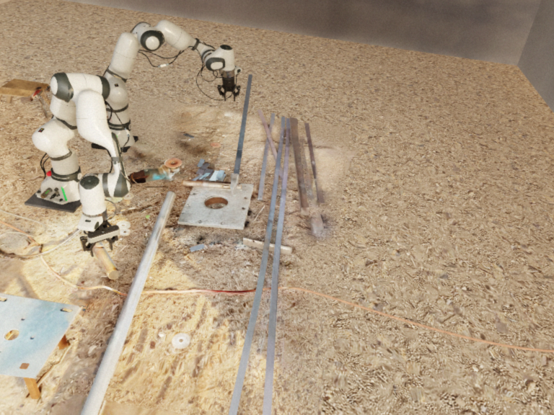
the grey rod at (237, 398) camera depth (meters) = 1.52
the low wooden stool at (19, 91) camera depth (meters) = 2.89
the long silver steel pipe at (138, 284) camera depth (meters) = 1.88
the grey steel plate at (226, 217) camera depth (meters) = 2.20
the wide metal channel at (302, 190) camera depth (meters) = 2.53
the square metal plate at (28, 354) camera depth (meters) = 1.48
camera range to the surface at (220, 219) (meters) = 2.19
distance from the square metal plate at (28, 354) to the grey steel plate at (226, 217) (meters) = 0.98
